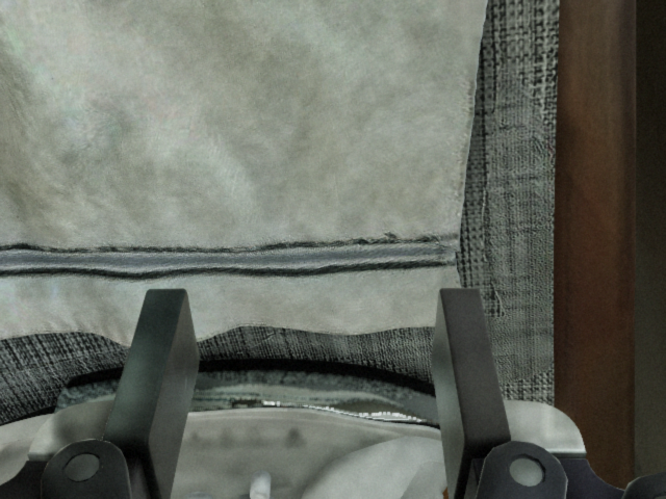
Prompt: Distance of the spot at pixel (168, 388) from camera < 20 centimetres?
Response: Yes

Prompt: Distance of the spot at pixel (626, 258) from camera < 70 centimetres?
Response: Yes

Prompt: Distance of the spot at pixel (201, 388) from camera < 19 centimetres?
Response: No

